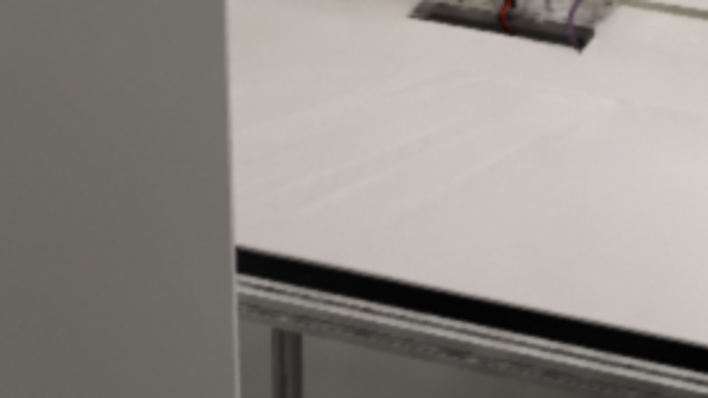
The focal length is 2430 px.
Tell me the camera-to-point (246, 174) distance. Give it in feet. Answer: Maybe 7.6 ft.
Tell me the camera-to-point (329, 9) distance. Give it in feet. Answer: Maybe 8.8 ft.
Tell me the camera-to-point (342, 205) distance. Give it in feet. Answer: Maybe 7.4 ft.
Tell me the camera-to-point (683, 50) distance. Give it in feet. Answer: Maybe 8.5 ft.
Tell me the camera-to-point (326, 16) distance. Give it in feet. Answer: Maybe 8.7 ft.
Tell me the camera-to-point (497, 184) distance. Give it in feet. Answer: Maybe 7.6 ft.
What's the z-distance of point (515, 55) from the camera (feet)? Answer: It's roughly 8.4 ft from the lens.
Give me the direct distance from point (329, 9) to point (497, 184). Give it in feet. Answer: They're about 1.5 ft apart.
